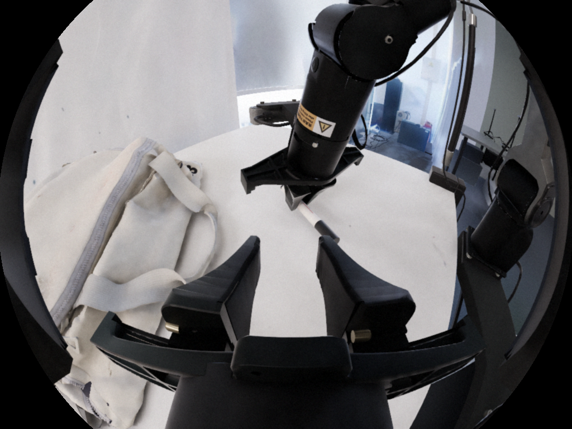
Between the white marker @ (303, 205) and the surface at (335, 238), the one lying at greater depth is the white marker @ (303, 205).
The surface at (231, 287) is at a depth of 6.6 centimetres.
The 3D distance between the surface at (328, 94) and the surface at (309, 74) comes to 3.0 centimetres.
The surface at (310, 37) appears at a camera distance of 12.0 centimetres.
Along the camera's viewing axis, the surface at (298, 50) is 112.9 centimetres out.
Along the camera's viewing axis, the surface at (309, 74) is 13.6 centimetres out.
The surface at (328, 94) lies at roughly 12.9 centimetres from the camera.
